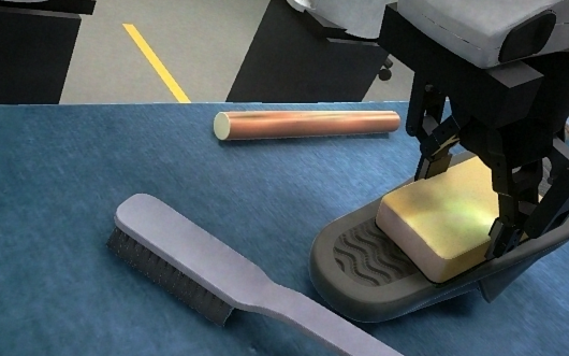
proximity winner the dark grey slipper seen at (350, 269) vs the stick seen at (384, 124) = dark grey slipper
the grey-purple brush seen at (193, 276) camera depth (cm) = 36.8
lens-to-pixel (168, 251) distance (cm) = 37.1
